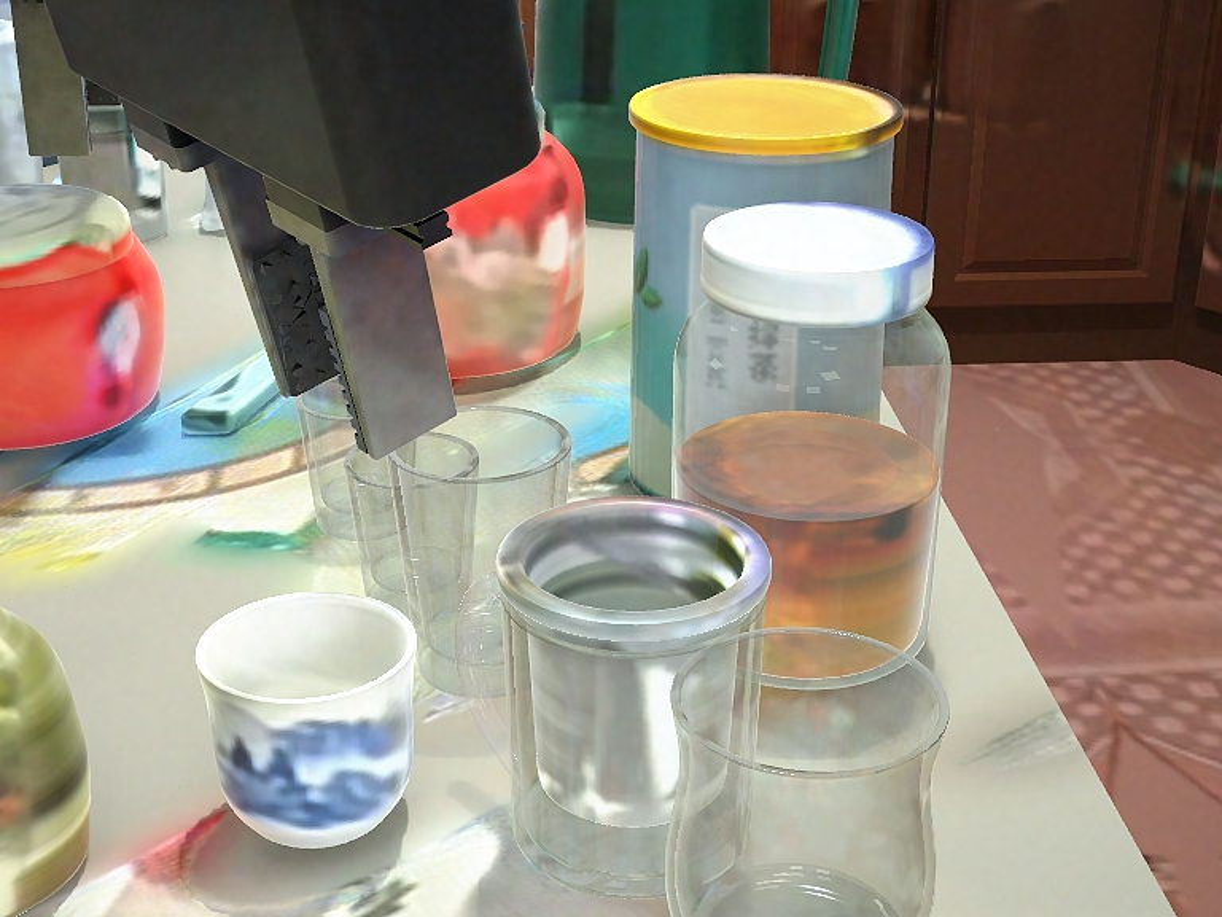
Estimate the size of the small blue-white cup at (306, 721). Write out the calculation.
Actual size: about 7.7 cm
Edge pixels: (306, 592), (306, 848)
Size in pixels = 848 - 592 = 256 px
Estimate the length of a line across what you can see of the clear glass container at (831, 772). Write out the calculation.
Actual size: about 6.2 cm
Edge pixels: (679, 772), (934, 772)
Size in pixels = 934 - 679 = 255 px
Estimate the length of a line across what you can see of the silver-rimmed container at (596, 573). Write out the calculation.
Actual size: about 7.4 cm
Edge pixels: (496, 573), (771, 573)
Size in pixels = 771 - 496 = 275 px
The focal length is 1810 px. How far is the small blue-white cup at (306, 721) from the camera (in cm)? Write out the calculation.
Depth = focal length * actual size / size in pixels = 1810 * 7.7 / 256 = 54.4 cm
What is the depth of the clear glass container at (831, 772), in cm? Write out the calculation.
Depth = focal length * actual size / size in pixels = 1810 * 6.2 / 255 = 44.0 cm
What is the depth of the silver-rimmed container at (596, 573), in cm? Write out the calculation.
Depth = focal length * actual size / size in pixels = 1810 * 7.4 / 275 = 48.7 cm
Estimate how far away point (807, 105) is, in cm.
69.5
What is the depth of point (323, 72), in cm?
31.7
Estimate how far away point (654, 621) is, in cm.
46.3
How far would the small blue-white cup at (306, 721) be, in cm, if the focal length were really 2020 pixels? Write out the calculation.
Depth = focal length * actual size / size in pixels = 2020 * 7.7 / 256 = 60.8 cm
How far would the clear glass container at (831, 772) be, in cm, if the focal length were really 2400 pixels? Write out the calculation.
Depth = focal length * actual size / size in pixels = 2400 * 6.2 / 255 = 58.4 cm
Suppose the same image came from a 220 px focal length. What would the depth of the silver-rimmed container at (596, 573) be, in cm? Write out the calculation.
Depth = focal length * actual size / size in pixels = 220 * 7.4 / 275 = 5.9 cm
